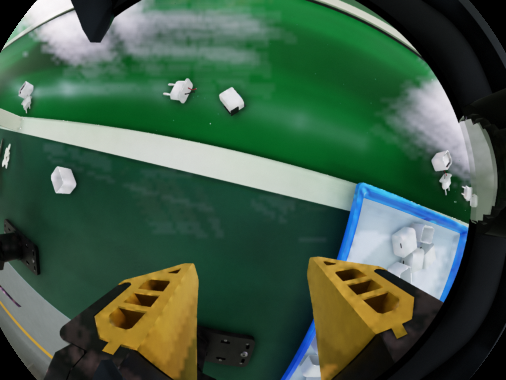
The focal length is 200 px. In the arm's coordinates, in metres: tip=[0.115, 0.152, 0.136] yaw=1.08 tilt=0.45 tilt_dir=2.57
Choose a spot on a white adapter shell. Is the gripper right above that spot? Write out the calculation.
White adapter shell: at (66, 180)
Where the gripper would land: (245, 225)
Offset right in the image ≈ -0.282 m
Offset up in the image ≈ 0.072 m
Image right, in the arm's axes = (cos(yaw), sin(yaw)) = (cos(1.08), sin(1.08)) = (0.471, 0.882)
Image up, in the arm's axes = (-sin(yaw), cos(yaw)) = (-0.882, 0.471)
Move = offset right × image right + offset up × image up = -0.282 × (0.471, 0.882) + 0.072 × (-0.882, 0.471) = (-0.196, -0.215) m
New position = tip + move = (0.115, 0.152) + (-0.196, -0.215) = (-0.081, -0.063) m
Distance to move = √((-0.196)² + (-0.215)²) = 0.291 m
Lined up (within 0.02 m)? 0.291 ≥ 0.02, so no
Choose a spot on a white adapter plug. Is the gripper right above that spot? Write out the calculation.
White adapter plug: at (183, 88)
Where the gripper would land: (245, 225)
Offset right in the image ≈ -0.080 m
Offset up in the image ≈ 0.192 m
Image right, in the arm's axes = (cos(yaw), sin(yaw)) = (cos(1.08), sin(1.08)) = (0.471, 0.882)
Image up, in the arm's axes = (-sin(yaw), cos(yaw)) = (-0.882, 0.471)
Move = offset right × image right + offset up × image up = -0.080 × (0.471, 0.882) + 0.192 × (-0.882, 0.471) = (-0.207, 0.020) m
New position = tip + move = (0.115, 0.152) + (-0.207, 0.020) = (-0.092, 0.172) m
Distance to move = √((-0.207)² + 0.020²) = 0.208 m
Lined up (within 0.02 m)? 0.208 ≥ 0.02, so no
